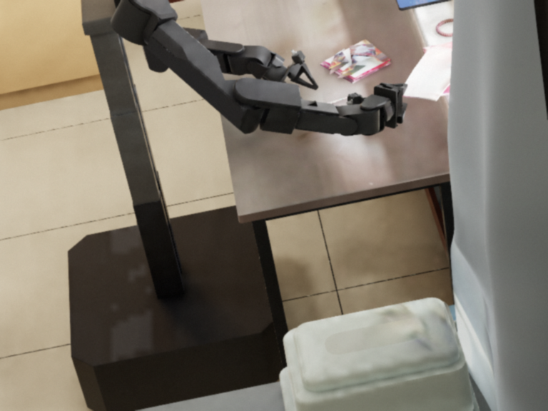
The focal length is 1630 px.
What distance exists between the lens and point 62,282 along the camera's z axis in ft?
17.381

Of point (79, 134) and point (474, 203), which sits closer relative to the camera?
point (474, 203)

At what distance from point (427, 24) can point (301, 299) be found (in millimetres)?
1039

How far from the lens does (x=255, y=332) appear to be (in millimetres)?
4599

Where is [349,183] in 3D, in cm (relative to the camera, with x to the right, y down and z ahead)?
(19.7, -5.8, 423.0)

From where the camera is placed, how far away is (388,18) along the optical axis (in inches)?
189.93

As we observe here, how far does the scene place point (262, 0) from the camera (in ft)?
16.477

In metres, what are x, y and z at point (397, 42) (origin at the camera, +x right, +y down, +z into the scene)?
(0.356, -0.471, 4.717)

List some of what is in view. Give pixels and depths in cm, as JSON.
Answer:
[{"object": "folded paper crane", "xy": [340, 61], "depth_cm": 464.7}]

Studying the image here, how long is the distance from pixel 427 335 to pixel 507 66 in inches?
44.52

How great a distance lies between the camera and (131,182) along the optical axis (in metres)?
4.516

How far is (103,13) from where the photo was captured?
13.811ft

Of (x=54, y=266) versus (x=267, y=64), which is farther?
(x=54, y=266)

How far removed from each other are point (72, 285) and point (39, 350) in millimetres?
294

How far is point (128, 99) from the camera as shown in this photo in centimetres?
435.6

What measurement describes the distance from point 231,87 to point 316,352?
0.696 m

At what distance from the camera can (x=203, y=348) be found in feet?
15.101

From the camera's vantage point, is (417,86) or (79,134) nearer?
(417,86)
